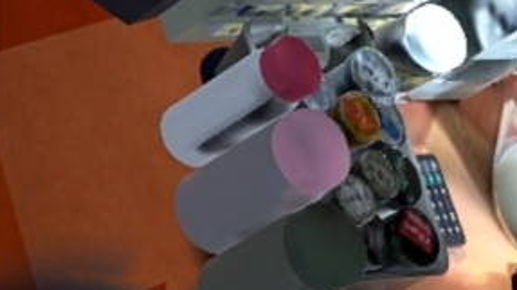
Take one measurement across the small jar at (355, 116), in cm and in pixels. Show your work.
Physical span: about 6.3 cm
Edge pixels: (342, 95), (372, 143)
Apparent span = sqrt((372 - 342)^2 + (143 - 95)^2) = 57 px
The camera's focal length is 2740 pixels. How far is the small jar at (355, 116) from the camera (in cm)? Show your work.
Depth = focal length * physical span / apparent span = 2740 * 6.3 / 57 = 302.8 cm
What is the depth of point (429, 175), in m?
3.249
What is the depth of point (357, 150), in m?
3.104
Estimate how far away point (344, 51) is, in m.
3.156
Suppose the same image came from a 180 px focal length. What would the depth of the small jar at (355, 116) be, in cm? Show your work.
Depth = focal length * physical span / apparent span = 180 * 6.3 / 57 = 19.9 cm
